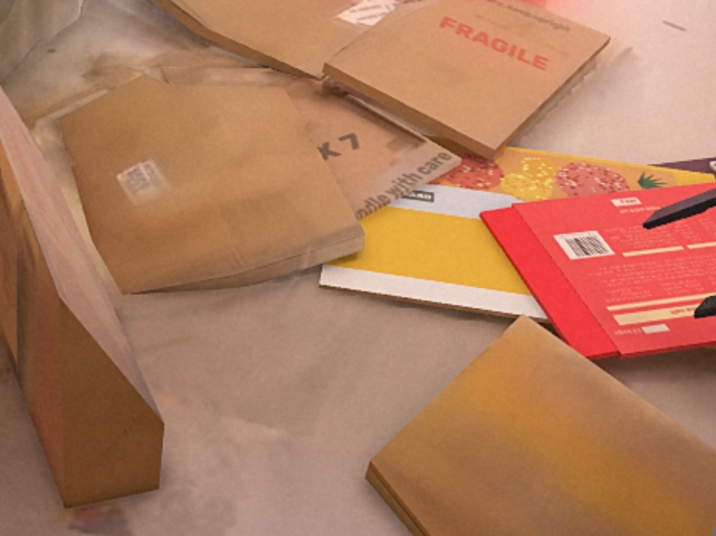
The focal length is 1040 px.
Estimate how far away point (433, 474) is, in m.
0.79
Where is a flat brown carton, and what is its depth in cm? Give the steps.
Position in the image: (140, 182)
Endpoints: (85, 216), (314, 141)
Apparent size = √((314 − 85)² + (216 − 141)²) = 241 px
Actual size ≈ 25.3 cm
Distance = focal length × actual size / apparent size = 1040 × 25.3 / 241 = 109.2 cm
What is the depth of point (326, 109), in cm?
119.8
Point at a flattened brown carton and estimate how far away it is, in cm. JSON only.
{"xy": [454, 54], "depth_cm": 129.5}
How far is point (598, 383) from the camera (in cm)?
84.9
